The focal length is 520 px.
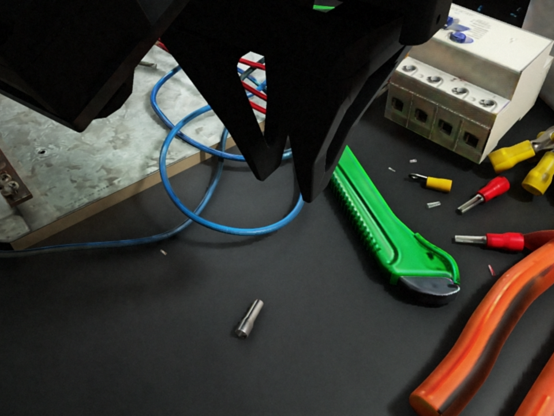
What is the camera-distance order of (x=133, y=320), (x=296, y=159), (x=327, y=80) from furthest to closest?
(x=133, y=320), (x=296, y=159), (x=327, y=80)

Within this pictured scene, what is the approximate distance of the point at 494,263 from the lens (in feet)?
0.936

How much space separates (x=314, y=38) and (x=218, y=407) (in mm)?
173

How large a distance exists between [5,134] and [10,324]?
0.147 metres

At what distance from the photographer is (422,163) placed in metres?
0.343

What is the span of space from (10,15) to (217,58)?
3.55 inches

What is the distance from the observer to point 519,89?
1.011ft

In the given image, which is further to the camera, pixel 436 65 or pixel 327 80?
pixel 436 65

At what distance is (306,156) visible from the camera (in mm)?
174

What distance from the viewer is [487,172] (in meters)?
0.335

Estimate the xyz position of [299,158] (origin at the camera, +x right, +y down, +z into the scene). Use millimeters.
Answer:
(8, -17, 178)

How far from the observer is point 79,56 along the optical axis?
88 millimetres

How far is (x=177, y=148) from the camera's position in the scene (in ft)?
1.124

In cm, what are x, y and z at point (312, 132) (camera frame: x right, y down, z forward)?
(1.1, -2.3, 15.8)

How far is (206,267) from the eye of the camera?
11.37 inches

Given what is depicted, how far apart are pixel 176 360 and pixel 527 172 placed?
0.820ft

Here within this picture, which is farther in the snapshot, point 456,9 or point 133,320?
point 456,9
